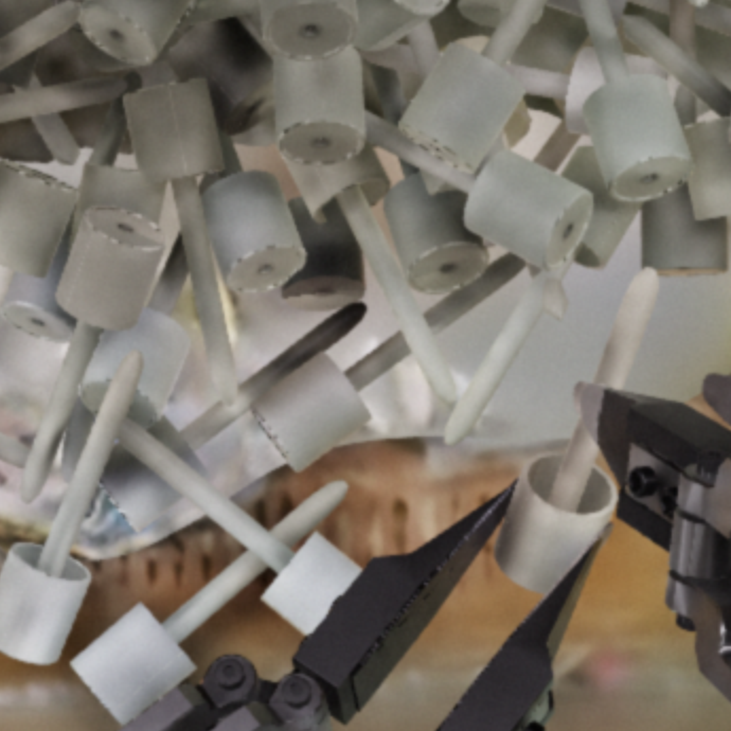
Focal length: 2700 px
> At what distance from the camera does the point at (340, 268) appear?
~0.617 metres
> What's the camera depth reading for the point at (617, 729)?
~0.602 metres
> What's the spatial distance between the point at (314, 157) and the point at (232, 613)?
~0.106 metres
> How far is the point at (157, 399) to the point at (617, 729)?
~0.126 metres
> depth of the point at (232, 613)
~0.617 metres
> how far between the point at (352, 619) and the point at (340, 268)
~0.125 metres
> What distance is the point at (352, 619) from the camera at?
~0.514 metres
